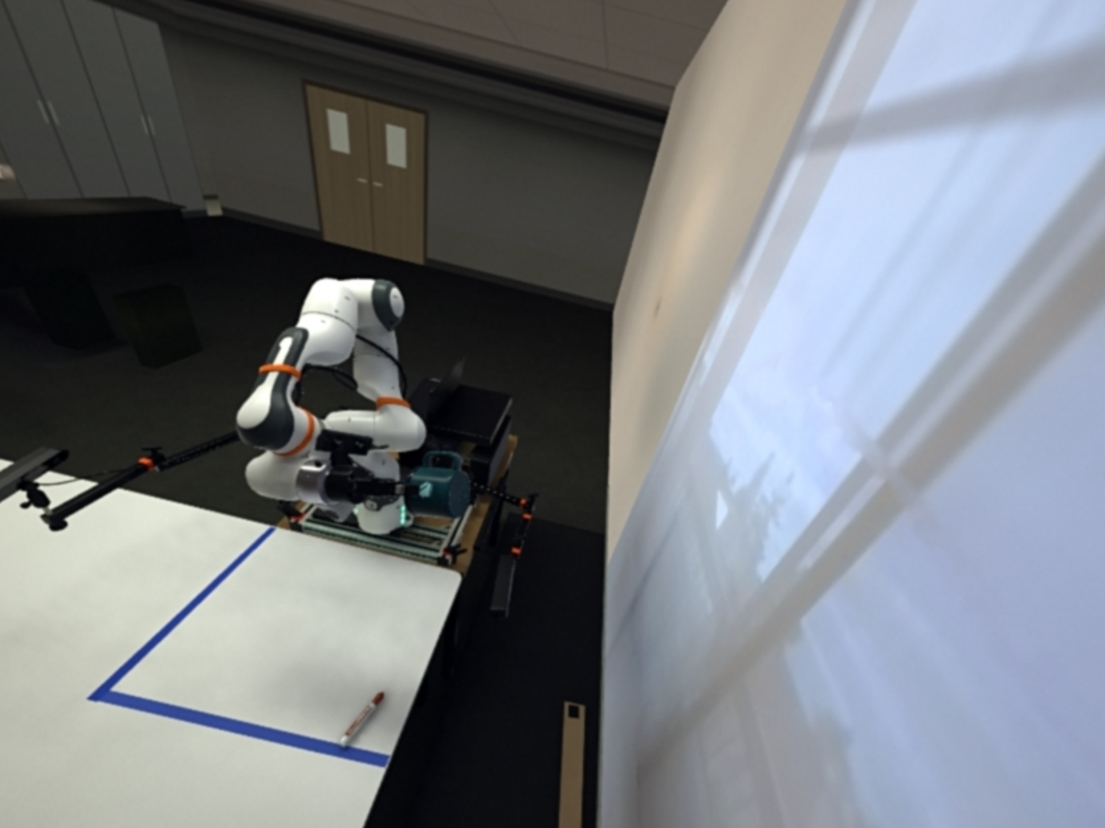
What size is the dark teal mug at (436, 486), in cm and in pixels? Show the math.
True span ≈ 12.8 cm
Edge pixels: (434, 517), (440, 451)
Apparent span = √((440 - 434)² + (517 - 451)²) = 66 px
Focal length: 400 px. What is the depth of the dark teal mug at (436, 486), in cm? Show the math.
Distance = focal length × true span / apparent span = 400 × 12.8 / 66 = 77.6 cm
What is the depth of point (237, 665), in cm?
92.8
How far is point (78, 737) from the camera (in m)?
0.777
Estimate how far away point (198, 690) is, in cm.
87.4
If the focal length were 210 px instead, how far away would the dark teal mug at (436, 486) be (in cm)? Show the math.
Distance = focal length × true span / apparent span = 210 × 12.8 / 66 = 40.7 cm
